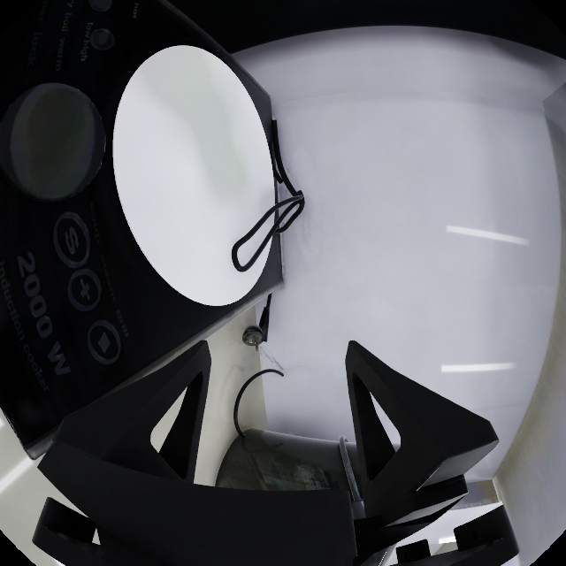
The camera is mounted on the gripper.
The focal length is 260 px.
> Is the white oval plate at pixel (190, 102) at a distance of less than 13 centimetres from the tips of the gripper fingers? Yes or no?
No.
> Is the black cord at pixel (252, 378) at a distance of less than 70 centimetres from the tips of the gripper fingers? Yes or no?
Yes.
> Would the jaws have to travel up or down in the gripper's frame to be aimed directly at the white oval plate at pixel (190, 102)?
Up.
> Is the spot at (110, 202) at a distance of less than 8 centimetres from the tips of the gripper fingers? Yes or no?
No.
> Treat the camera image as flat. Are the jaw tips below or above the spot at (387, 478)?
Above.
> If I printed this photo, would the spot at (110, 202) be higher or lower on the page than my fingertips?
Higher.
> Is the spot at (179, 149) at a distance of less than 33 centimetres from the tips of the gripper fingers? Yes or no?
Yes.
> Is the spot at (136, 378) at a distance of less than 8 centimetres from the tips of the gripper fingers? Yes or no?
No.
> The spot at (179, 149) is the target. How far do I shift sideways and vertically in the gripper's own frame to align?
8.4 centimetres to the left, 9.5 centimetres up.
